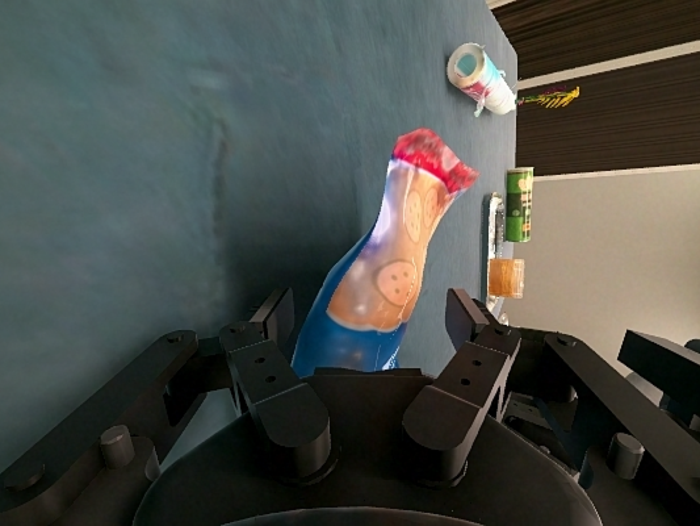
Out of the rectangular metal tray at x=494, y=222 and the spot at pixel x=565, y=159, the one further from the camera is the spot at pixel x=565, y=159.
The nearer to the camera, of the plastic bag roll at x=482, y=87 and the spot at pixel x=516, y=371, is the spot at pixel x=516, y=371.
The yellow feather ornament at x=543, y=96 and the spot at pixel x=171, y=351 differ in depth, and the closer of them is the spot at pixel x=171, y=351.
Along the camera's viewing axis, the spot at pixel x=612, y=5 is 86.5cm out.
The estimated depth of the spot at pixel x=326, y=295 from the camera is 12.0cm.
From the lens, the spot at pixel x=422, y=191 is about 13.7cm away.
